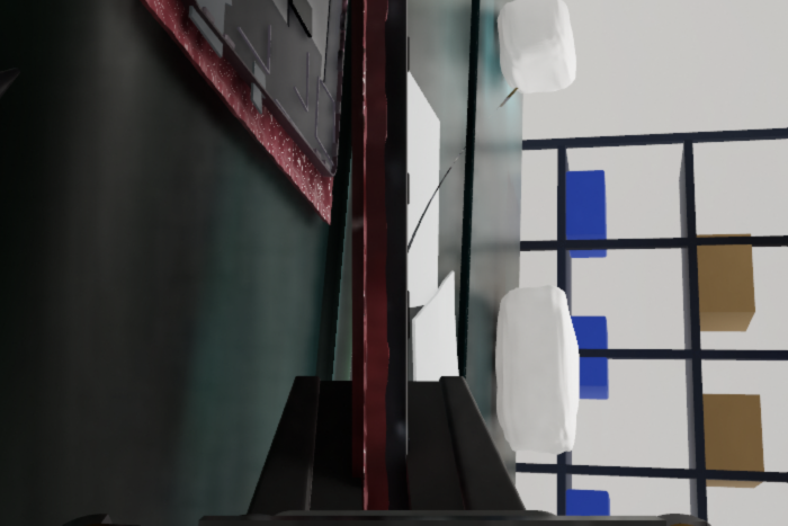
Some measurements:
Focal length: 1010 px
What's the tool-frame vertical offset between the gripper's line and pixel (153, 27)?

0.06 metres up

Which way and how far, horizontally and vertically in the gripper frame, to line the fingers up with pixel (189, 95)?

0.06 metres left, 0.04 metres up

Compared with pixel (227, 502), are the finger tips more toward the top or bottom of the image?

top

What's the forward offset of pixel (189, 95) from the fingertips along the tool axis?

~0.16 metres

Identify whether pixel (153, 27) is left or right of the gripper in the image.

left

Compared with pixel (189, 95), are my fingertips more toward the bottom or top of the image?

bottom

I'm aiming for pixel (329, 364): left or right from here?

left

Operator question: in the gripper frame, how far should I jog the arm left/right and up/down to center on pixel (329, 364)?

0.02 metres left, 0.09 metres down

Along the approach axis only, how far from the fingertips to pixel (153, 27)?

~0.14 metres

